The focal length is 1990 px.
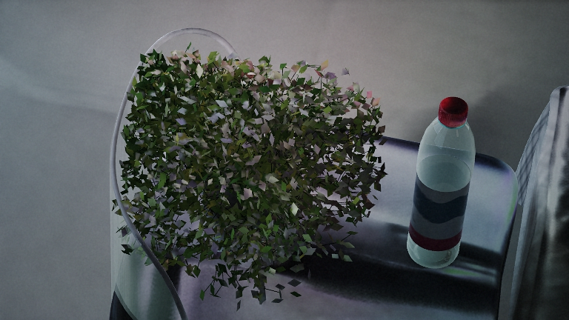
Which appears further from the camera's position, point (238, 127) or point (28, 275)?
point (28, 275)

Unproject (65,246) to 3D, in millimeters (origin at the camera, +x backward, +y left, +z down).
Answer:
(-3268, 360, 142)

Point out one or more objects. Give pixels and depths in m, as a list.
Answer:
- clear water bottle (445, 178): 2.185 m
- potted plant (244, 194): 2.083 m

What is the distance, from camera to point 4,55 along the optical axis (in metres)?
3.596

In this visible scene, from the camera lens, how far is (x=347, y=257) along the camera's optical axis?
217.1 cm

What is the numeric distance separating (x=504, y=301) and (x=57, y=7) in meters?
1.043

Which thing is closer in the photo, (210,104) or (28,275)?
(210,104)

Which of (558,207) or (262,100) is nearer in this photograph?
(262,100)

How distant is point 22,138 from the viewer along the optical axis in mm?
3445

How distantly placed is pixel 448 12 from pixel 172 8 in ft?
1.709

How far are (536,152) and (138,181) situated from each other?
0.638m

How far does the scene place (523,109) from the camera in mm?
3571

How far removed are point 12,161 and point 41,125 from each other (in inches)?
3.98

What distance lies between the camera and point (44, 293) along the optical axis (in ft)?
10.472

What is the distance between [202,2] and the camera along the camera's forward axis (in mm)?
3733

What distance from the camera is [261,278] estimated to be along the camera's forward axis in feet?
7.077

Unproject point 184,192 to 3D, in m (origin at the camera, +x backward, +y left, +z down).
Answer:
(-2.158, 0.109, 0.036)

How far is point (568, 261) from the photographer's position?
2316 millimetres
